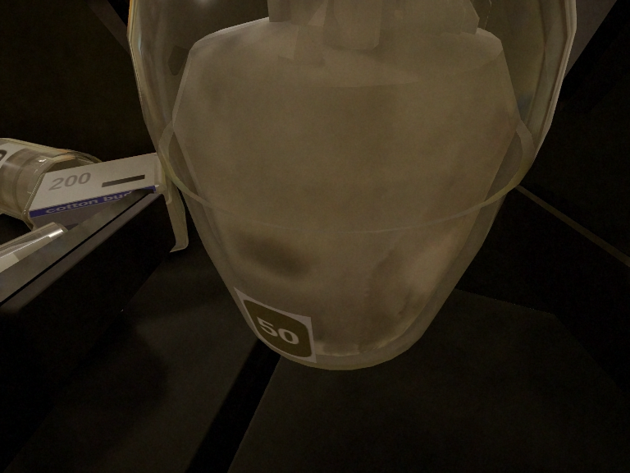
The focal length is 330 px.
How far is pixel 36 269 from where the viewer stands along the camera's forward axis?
4.9cm

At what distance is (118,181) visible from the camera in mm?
200

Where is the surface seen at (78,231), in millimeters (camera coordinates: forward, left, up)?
(60, 44, 1)

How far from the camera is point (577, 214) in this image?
0.060 meters

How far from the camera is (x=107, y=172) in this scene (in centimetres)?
20.8

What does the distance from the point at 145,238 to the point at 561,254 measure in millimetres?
81

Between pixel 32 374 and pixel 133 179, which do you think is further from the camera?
pixel 133 179

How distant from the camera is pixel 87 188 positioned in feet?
0.640

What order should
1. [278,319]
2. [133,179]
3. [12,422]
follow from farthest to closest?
1. [133,179]
2. [278,319]
3. [12,422]

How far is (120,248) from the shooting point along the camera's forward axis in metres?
0.062

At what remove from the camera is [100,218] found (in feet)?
0.212

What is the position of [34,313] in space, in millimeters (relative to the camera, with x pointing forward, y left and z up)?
(44, 38, -10)

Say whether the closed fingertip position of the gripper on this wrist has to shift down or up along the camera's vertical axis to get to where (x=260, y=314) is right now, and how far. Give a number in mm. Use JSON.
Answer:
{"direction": "down", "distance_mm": 21}

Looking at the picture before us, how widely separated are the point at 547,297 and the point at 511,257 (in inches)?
0.54

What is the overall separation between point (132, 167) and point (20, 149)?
9.7cm

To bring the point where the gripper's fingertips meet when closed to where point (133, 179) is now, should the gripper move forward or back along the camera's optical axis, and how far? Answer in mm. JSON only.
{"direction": "forward", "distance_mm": 121}

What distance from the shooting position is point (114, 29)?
62 millimetres

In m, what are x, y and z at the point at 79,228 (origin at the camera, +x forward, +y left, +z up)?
(0.061, 0.044, 0.001)

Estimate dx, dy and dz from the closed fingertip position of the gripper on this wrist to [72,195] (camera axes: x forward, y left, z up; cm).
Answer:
(10.9, 14.5, 1.9)

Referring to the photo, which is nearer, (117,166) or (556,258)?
(556,258)

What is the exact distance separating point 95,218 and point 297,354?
0.052 meters

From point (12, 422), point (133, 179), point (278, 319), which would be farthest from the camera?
point (133, 179)

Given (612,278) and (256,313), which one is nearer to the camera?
(612,278)

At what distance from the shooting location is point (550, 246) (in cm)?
6.1

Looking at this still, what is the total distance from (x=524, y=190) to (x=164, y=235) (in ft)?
0.270

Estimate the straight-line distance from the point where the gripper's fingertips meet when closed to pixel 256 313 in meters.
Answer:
0.029
